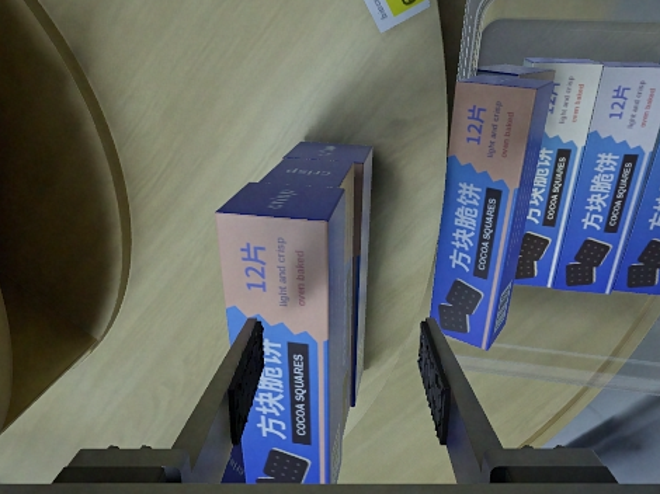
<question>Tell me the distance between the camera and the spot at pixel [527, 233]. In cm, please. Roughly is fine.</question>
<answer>45 centimetres</answer>
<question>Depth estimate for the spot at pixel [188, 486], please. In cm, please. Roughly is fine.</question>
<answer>10 centimetres</answer>
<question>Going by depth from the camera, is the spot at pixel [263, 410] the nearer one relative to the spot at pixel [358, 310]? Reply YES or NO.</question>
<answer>YES</answer>
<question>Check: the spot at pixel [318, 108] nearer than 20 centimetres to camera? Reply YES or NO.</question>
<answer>NO</answer>
